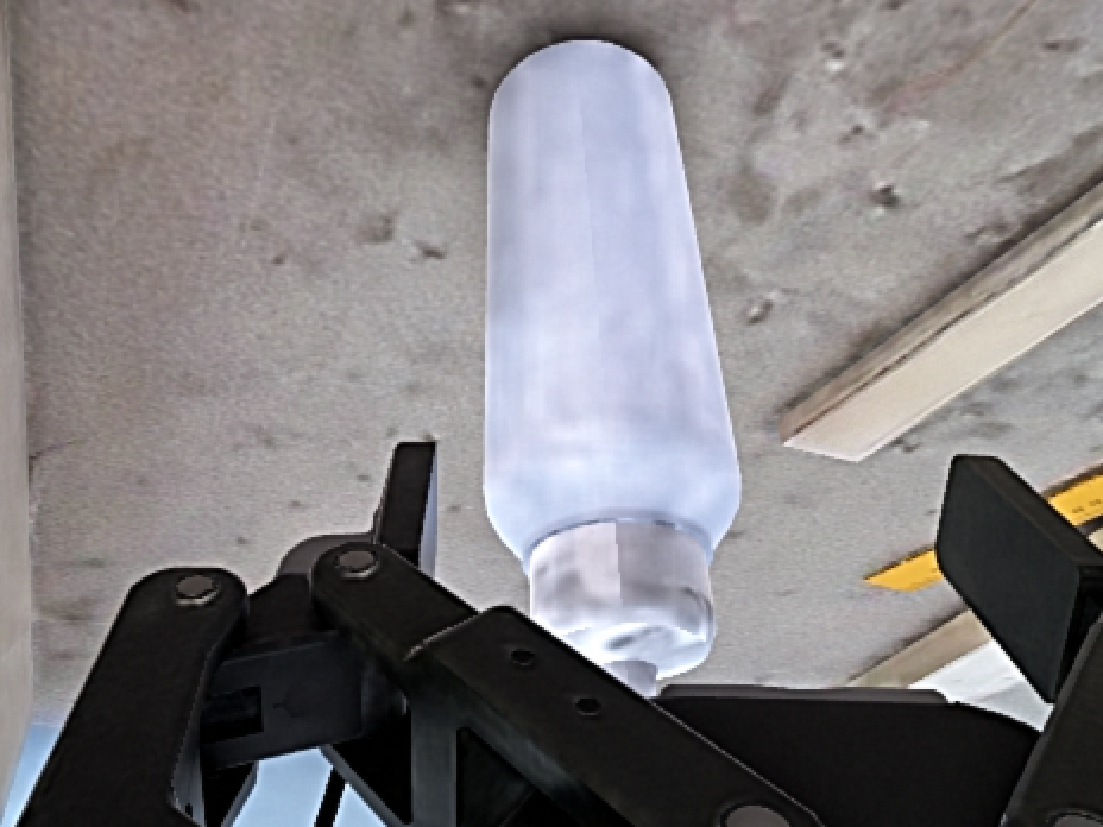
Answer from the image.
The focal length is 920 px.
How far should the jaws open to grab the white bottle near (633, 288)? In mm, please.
I'd say 52mm.

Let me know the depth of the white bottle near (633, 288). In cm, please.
Looks like 20.1cm.

